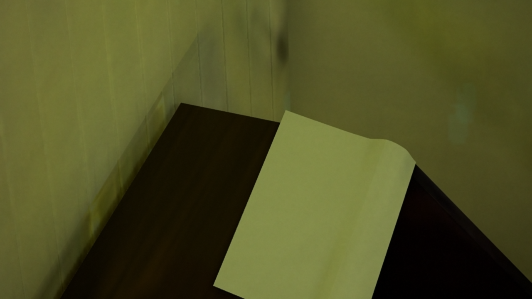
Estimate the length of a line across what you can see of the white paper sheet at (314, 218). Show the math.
Actual span ≈ 16.8 cm
Edges: (249, 197), (389, 243)
Apparent span = √((389 - 249)² + (243 - 197)²) = 147 px
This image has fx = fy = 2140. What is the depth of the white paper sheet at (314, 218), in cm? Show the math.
Distance from the camera = focal length · actual span / apparent span = 2140 · 16.8 / 147 = 244.6 cm
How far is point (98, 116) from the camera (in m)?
2.34
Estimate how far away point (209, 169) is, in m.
2.43
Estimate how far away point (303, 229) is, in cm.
234.7
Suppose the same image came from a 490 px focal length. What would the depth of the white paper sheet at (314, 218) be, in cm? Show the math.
Distance from the camera = focal length · actual span / apparent span = 490 · 16.8 / 147 = 56.0 cm
